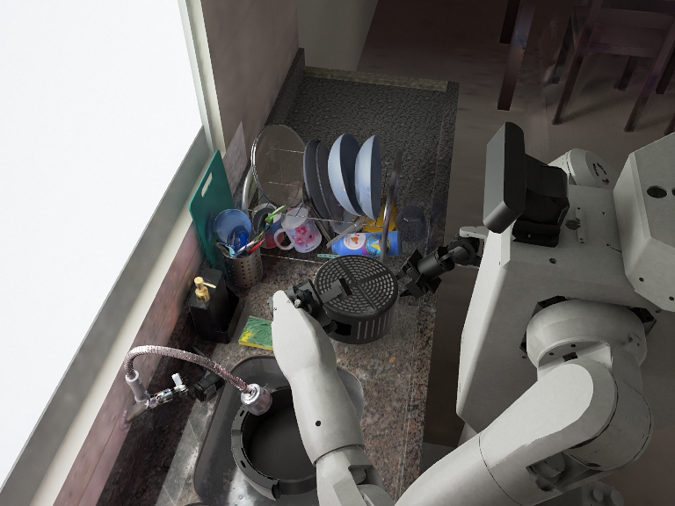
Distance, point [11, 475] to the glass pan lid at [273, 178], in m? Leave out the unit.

0.88

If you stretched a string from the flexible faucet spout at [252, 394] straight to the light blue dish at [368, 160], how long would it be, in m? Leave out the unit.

0.60

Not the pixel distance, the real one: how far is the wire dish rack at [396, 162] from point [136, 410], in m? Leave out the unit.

0.85

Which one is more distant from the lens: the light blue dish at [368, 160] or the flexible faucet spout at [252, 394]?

light blue dish

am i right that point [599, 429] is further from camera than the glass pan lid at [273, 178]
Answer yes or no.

no

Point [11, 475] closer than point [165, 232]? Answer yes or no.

yes

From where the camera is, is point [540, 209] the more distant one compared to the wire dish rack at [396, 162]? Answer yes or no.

no

